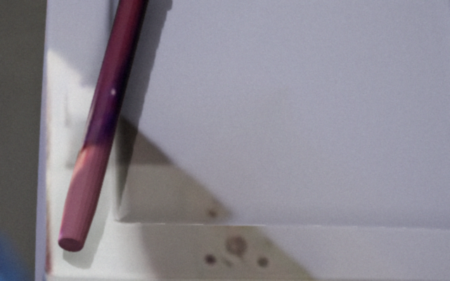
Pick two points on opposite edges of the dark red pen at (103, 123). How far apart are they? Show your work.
True span ≈ 1.0 cm
Edges: (87, 120), (117, 127)
Span in pixels = √((117 − 87)² + (127 − 120)²) = 31 px
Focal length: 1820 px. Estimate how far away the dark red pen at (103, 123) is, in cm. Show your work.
Depth = focal length × true span ÷ span in pixels = 1820 × 1.0 ÷ 31 = 58.7 cm
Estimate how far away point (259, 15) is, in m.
0.652
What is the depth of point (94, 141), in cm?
59.0
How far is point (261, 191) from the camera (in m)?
0.608
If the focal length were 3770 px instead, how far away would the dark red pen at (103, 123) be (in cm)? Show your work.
Depth = focal length × true span ÷ span in pixels = 3770 × 1.0 ÷ 31 = 121.6 cm
